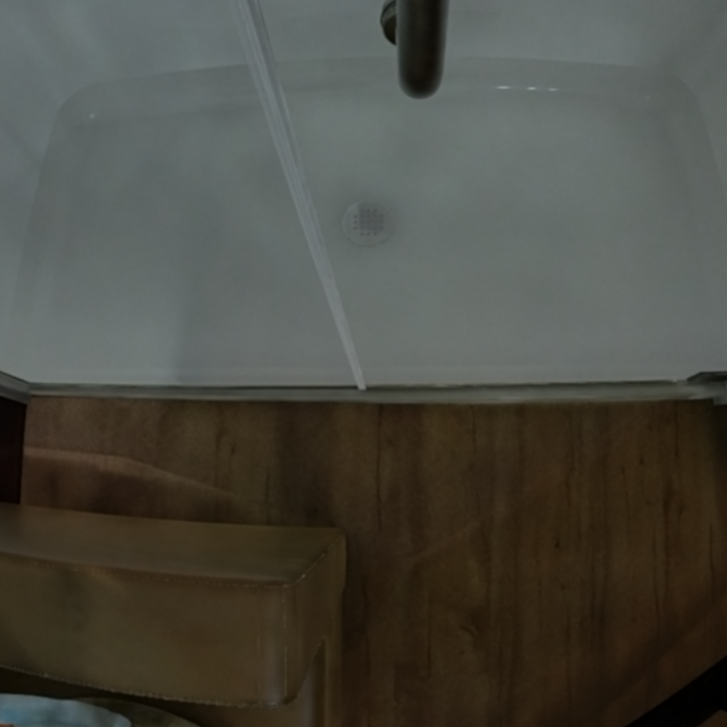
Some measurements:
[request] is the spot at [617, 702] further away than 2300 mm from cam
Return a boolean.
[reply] false
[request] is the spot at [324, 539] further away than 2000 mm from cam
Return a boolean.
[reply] false
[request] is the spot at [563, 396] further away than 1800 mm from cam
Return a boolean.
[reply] false
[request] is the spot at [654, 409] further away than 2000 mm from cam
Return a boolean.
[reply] false
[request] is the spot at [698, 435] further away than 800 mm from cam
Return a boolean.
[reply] true
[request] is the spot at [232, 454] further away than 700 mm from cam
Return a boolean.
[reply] true
